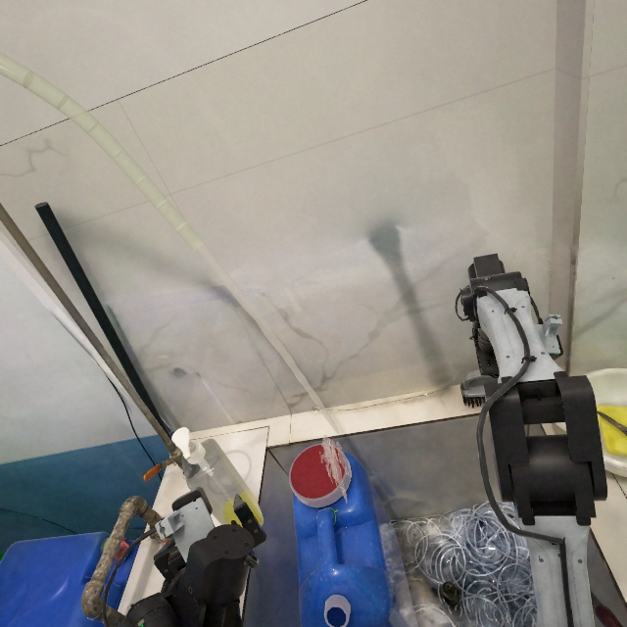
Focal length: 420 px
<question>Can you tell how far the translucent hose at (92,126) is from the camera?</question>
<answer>46.6 cm</answer>
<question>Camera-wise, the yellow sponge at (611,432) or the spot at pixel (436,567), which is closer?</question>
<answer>the yellow sponge at (611,432)</answer>
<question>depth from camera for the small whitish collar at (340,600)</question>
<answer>68.7 cm</answer>
